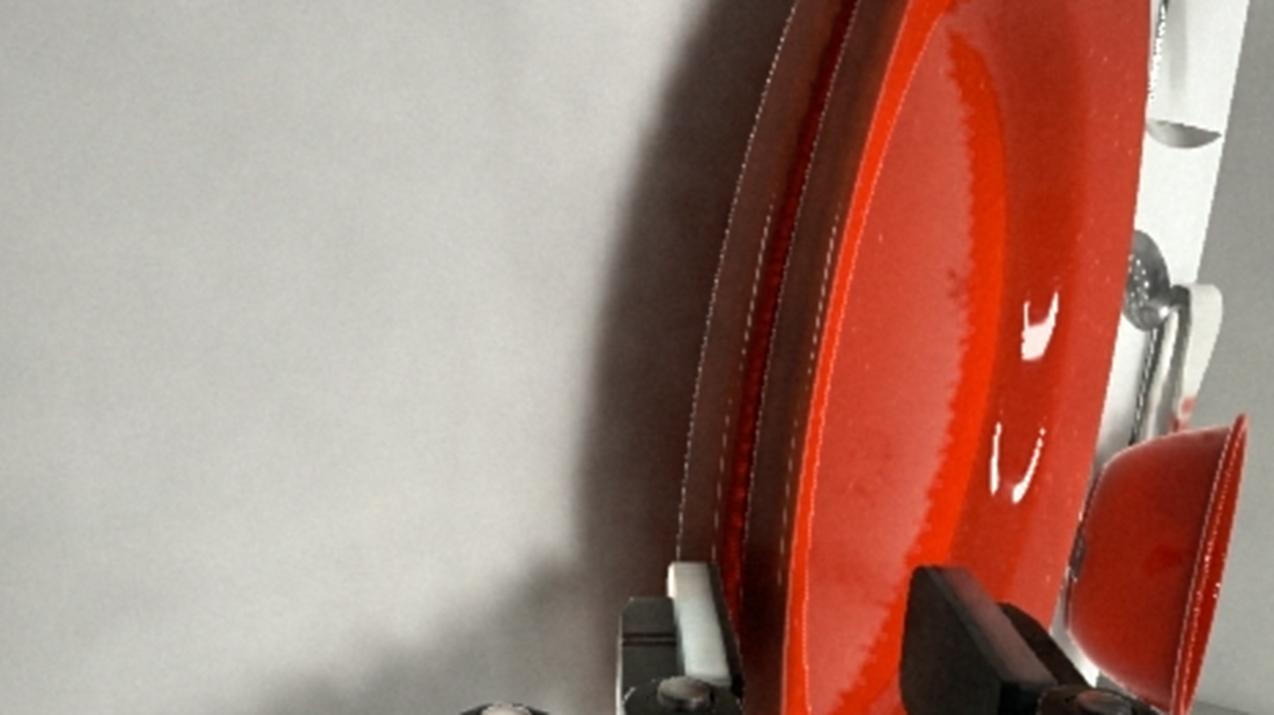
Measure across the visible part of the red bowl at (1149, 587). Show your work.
Physical size ≈ 13.1 cm
Opposite edges: (1120, 687), (1177, 433)
Apparent size = sqrt((1177 - 1120)^2 + (687 - 433)^2) = 260 px
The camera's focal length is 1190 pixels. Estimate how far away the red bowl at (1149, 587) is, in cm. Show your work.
Distance = focal length * physical size / apparent size = 1190 * 13.1 / 260 = 60.0 cm
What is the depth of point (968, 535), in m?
0.35
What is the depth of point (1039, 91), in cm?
29.7
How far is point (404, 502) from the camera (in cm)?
14.6
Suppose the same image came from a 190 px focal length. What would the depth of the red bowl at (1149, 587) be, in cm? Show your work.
Distance = focal length * physical size / apparent size = 190 * 13.1 / 260 = 9.6 cm
